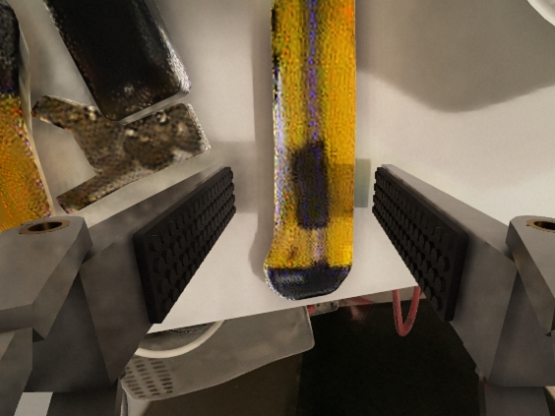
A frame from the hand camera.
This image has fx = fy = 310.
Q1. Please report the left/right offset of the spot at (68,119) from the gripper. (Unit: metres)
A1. 0.099 m to the left

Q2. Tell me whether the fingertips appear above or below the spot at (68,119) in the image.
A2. below

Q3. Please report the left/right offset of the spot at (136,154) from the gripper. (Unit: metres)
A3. 0.072 m to the left

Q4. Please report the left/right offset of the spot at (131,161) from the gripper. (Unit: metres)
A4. 0.075 m to the left

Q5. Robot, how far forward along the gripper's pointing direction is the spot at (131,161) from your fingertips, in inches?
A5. ~0.4 in

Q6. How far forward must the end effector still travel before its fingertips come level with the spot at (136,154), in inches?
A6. ~0.4 in

